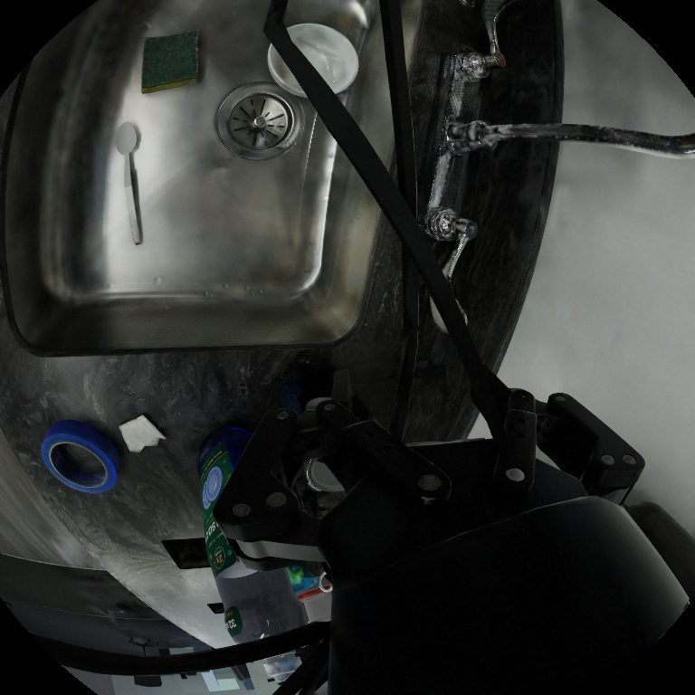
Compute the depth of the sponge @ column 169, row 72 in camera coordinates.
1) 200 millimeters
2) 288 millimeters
1
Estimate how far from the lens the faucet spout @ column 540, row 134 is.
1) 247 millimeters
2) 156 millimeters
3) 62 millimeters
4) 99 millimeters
2
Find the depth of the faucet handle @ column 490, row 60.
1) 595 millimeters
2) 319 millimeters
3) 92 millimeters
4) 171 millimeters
4
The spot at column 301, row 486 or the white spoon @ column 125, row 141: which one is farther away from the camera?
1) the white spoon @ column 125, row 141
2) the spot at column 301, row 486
2
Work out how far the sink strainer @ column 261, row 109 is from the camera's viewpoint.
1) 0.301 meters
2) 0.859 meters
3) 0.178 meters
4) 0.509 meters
1
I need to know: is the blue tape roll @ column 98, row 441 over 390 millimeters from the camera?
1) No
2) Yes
1
